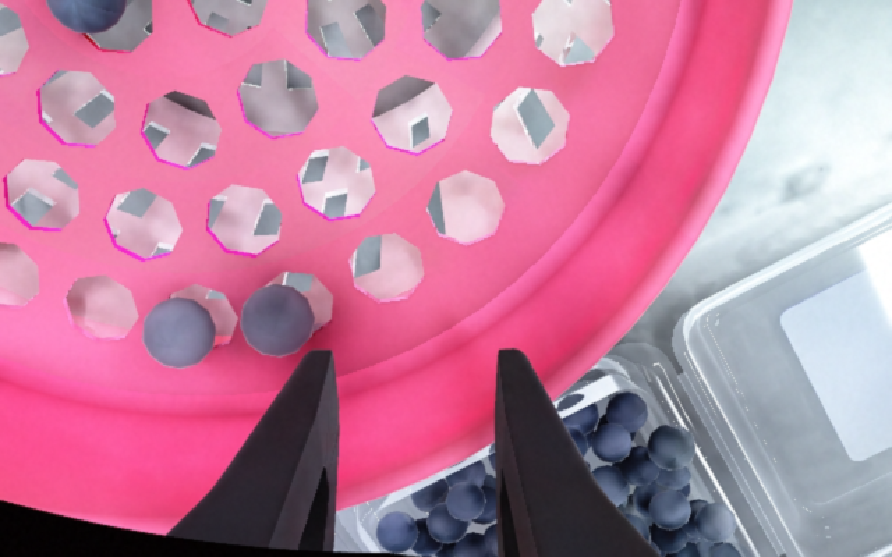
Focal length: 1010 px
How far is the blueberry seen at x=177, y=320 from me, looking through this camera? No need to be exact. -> About 0.18 m
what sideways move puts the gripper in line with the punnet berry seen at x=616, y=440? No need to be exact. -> 0.06 m right
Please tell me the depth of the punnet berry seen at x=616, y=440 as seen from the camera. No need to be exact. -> About 0.32 m
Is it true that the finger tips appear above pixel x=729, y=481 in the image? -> Yes
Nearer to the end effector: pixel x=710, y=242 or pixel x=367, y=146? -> Pixel x=367, y=146
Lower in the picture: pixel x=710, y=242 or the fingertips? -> The fingertips
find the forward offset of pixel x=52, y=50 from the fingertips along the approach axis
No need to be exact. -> About 0.06 m
